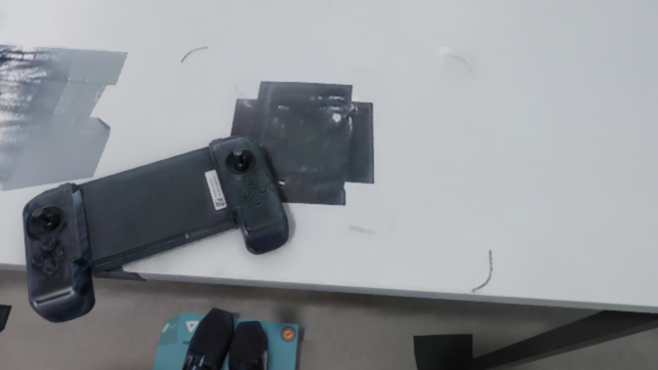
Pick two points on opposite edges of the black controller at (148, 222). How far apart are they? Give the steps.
Actual span ≈ 21.7 cm
Endpoints: (26, 265), (273, 180)
Span in the image = √((273 - 26)² + (265 - 180)²) = 261 px
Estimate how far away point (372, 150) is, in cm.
45.1
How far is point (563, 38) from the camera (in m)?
0.529
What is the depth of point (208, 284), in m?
1.162
